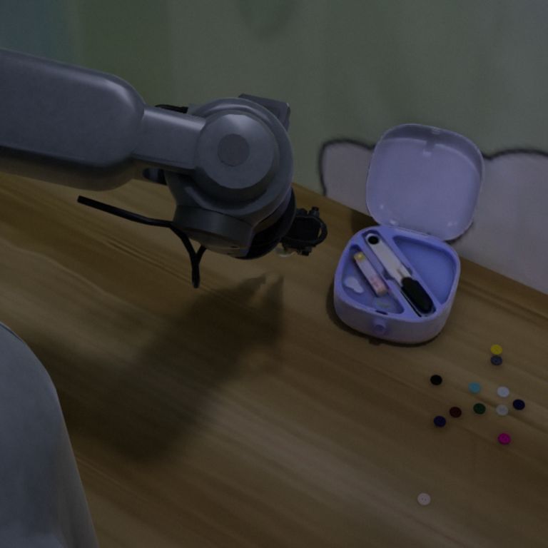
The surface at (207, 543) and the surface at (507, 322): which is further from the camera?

the surface at (507, 322)

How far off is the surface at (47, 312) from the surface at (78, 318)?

about 3.4 cm

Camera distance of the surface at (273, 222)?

about 83.9 cm

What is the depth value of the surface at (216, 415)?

about 99.9 cm

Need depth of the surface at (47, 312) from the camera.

about 108.0 cm

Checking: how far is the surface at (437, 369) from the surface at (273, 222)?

about 28.3 cm

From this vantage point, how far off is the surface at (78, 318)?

about 107.5 cm

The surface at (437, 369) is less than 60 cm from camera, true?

no

